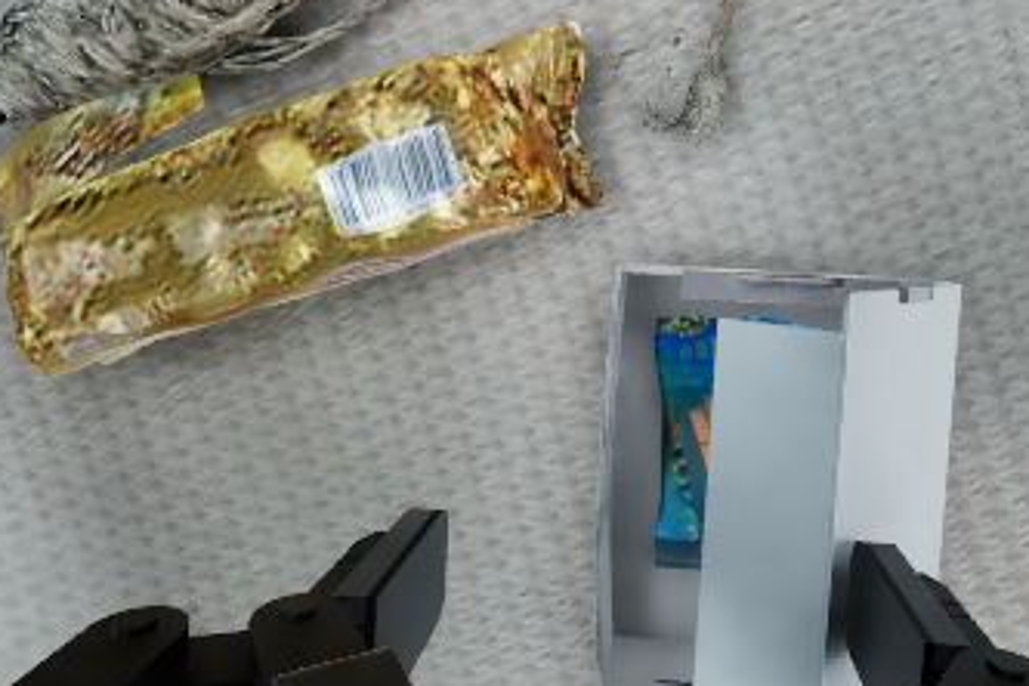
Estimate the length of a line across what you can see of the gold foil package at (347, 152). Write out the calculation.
True size ≈ 17.6 cm
Endpoints: (3, 263), (583, 77)
Apparent size = √((583 − 3)² + (263 − 77)²) = 609 px
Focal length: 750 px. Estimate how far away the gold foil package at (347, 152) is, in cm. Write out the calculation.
Depth = focal length × true size / apparent size = 750 × 17.6 / 609 = 21.7 cm
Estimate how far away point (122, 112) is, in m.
0.220
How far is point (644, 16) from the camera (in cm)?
24.9
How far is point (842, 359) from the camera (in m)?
0.133
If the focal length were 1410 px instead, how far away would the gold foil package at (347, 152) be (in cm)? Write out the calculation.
Depth = focal length × true size / apparent size = 1410 × 17.6 / 609 = 40.7 cm
